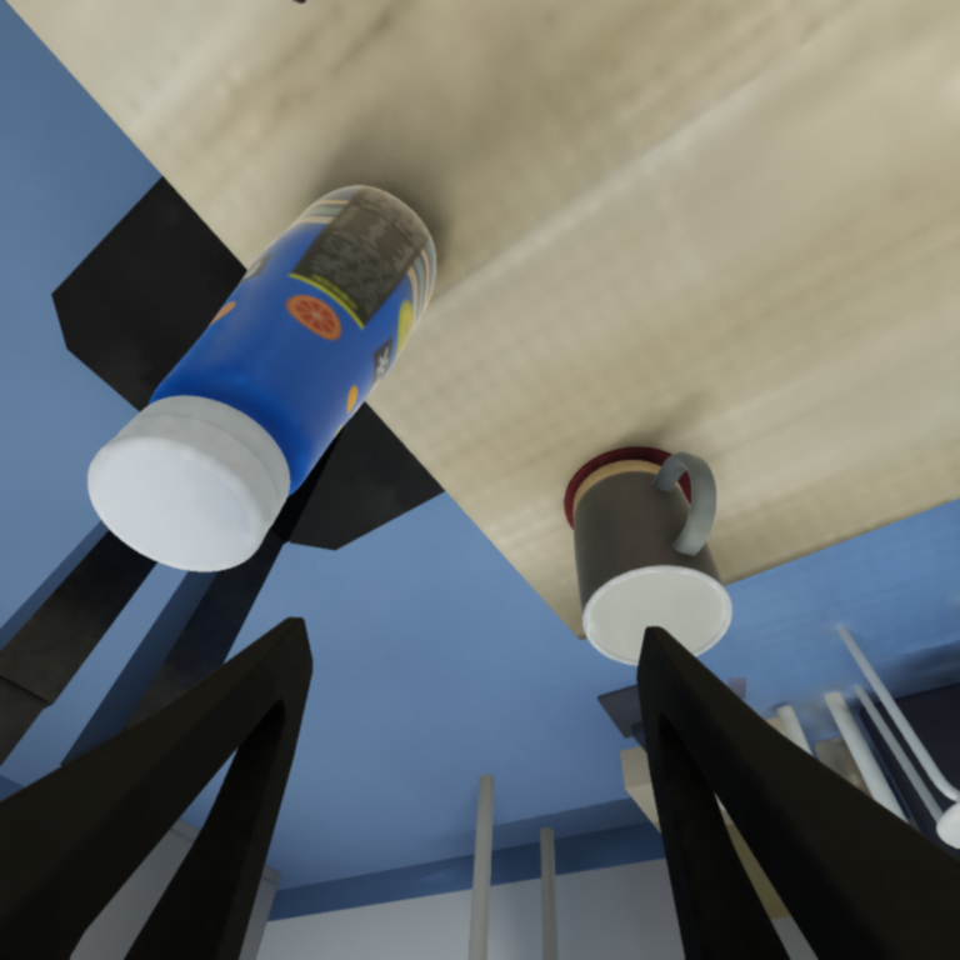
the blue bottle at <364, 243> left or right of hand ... left
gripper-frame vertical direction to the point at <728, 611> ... down
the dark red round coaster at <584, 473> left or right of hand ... right
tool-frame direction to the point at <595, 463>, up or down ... down
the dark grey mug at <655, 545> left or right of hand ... right
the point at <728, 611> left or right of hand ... right
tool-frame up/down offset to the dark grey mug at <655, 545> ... down 0.094 m
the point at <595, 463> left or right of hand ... right
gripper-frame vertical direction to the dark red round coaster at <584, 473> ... down
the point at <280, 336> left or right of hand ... left
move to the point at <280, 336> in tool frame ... left 0.059 m, up 0.038 m, forward 0.079 m
